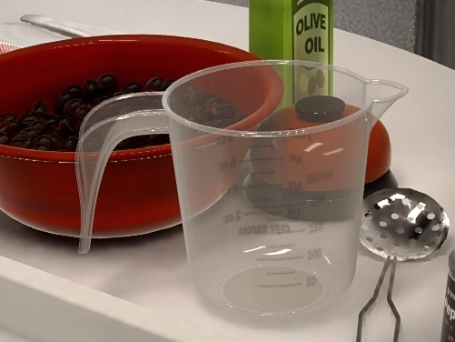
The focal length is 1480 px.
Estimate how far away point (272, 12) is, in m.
0.722
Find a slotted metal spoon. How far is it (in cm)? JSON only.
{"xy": [427, 234], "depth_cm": 63.7}
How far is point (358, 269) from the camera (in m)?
0.622
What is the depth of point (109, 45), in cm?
74.7
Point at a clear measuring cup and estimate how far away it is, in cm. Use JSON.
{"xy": [259, 217], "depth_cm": 55.4}
